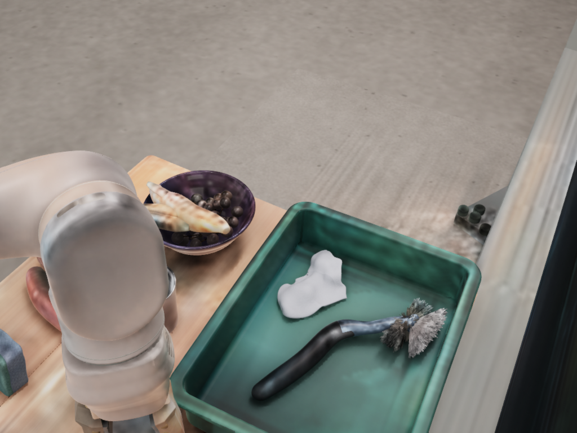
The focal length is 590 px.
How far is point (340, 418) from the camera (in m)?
0.691
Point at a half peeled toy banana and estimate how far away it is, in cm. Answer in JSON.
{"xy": [168, 216], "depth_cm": 80.7}
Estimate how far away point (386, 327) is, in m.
0.750
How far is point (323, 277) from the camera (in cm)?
81.5
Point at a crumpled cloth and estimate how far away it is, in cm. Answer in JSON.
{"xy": [301, 296], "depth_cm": 79.1}
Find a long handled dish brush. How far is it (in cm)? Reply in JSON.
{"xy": [329, 336], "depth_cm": 74.1}
